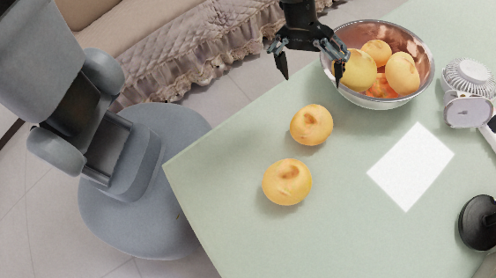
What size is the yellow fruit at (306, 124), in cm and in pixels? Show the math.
Actual span: about 8.6 cm
Edges: (290, 124), (332, 124)
Span in the image = 332 - 290 = 42 px
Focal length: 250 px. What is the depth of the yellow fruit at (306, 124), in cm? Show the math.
Depth = focal length * actual span / span in the image = 250 * 8.6 / 42 = 51.2 cm
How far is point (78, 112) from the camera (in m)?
0.390
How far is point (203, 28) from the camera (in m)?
1.003
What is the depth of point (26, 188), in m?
1.039
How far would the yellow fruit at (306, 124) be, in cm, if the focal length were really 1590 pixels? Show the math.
Depth = focal length * actual span / span in the image = 1590 * 8.6 / 42 = 325.6 cm
